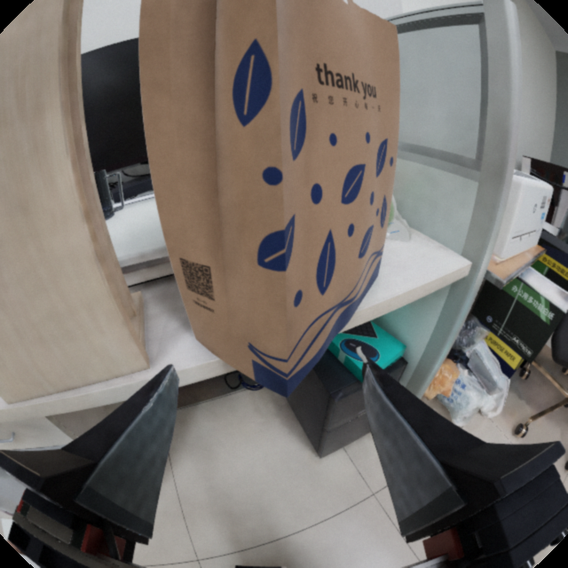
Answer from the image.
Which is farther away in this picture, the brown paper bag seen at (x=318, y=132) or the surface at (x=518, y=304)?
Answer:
The surface at (x=518, y=304)
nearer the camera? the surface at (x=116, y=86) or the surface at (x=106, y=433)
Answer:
The surface at (x=106, y=433)
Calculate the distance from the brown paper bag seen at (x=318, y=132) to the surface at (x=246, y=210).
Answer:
6 cm
